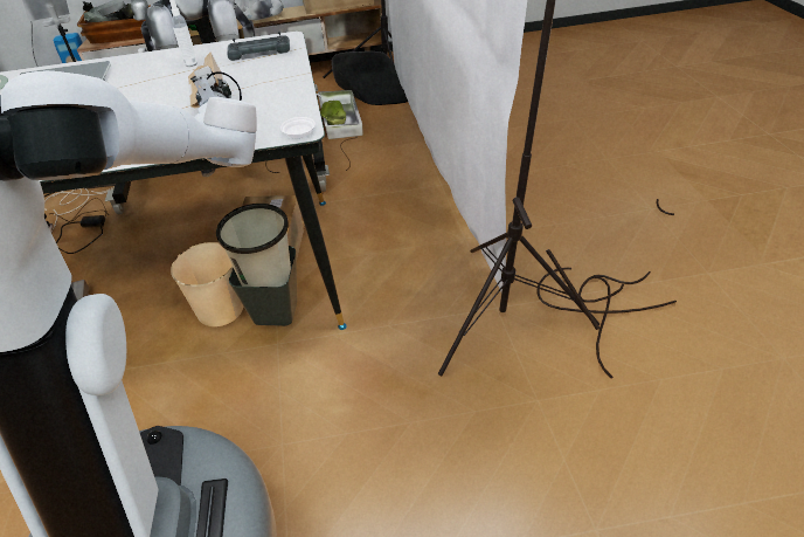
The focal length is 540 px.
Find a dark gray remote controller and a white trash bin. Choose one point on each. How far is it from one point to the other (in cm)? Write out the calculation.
Dark gray remote controller: pixel (235, 54), depth ~ 179.2 cm
White trash bin: pixel (274, 257), depth ~ 173.3 cm
Offset across the image ~ 68.6 cm
Depth offset = 179.2 - 173.3 = 5.9 cm
Distance = sqrt(offset across the image**2 + depth offset**2) = sqrt(68.6**2 + 5.9**2) = 68.9 cm
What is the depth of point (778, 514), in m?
1.379
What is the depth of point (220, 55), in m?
1.862
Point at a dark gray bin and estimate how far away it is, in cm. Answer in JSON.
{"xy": [279, 305], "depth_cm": 186.6}
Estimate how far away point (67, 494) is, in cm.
94.5
